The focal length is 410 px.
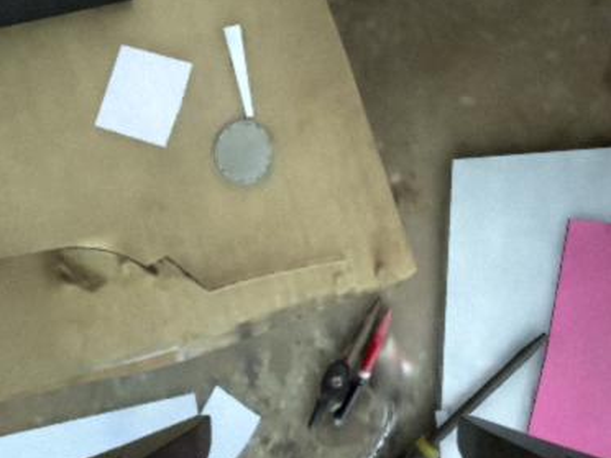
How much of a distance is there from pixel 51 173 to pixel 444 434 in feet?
0.72

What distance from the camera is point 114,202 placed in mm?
176

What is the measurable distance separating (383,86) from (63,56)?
0.473 feet

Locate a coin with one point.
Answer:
(237,150)

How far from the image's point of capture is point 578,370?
204 millimetres

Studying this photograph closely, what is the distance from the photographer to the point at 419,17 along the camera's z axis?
194 mm

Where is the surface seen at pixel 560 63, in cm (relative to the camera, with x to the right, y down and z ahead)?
(12.8, -8.3, 19.5)

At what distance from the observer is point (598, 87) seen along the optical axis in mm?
196

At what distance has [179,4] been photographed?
165 mm

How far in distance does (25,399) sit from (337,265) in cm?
18.7

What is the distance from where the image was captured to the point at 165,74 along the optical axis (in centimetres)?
16.7

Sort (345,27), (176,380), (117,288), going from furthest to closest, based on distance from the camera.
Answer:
(176,380)
(345,27)
(117,288)

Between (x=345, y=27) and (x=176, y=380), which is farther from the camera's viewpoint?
(x=176, y=380)

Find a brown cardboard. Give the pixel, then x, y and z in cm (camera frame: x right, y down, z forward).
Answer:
(59,235), at (-10.6, 0.2, 17.8)

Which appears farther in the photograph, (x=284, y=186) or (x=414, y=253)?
(x=414, y=253)

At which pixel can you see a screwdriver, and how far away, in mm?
(421, 450), 205 mm

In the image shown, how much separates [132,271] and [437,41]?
6.95 inches

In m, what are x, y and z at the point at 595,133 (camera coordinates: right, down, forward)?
(0.147, -0.049, 0.199)

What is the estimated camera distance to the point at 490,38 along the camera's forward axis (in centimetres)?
19.5

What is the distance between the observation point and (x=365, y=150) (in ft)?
0.56
